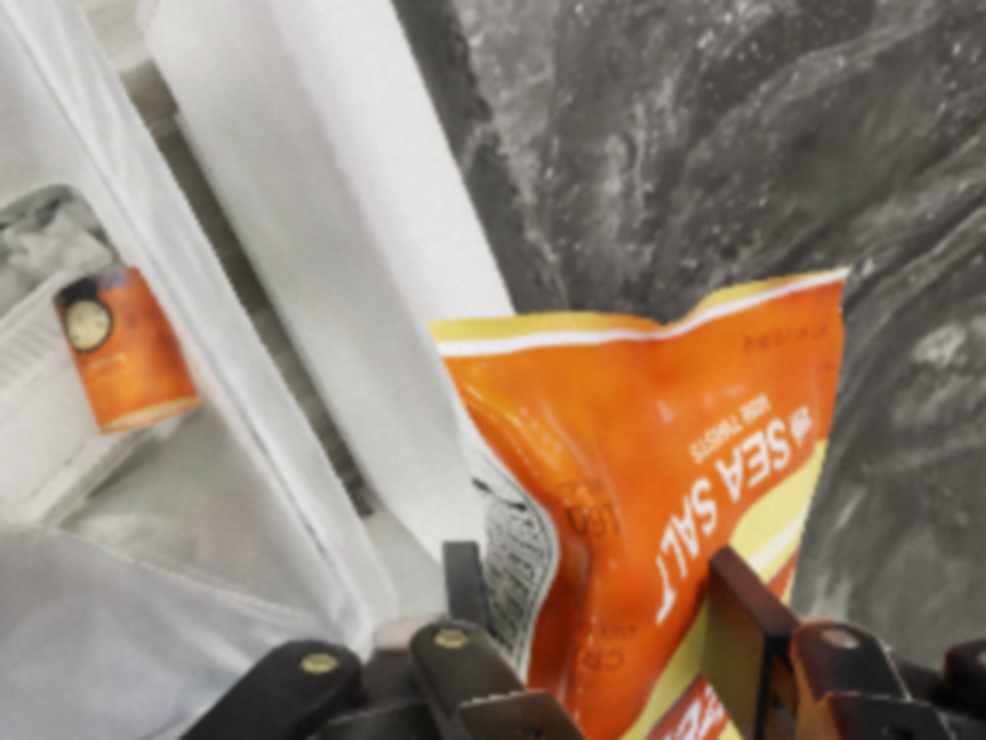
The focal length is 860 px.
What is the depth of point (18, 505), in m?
0.674
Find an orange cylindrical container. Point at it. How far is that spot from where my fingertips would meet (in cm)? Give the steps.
Where the fingertips would meet: pixel (581, 588), depth ≈ 16.9 cm
Orange cylindrical container: pixel (138, 364), depth ≈ 60.7 cm
Ahead = object depth − fingertip depth = 60.7 − 16.9 = 43.8 cm
Right of the fingertips ≈ -22.7 cm
Down from the fingertips ≈ -8.8 cm
Distance = √(ahead² + right² + down²) = √(43.8² + (-22.7)² + (-8.8)²) = 50.1 cm
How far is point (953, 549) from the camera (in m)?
0.328
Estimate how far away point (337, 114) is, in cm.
41.3
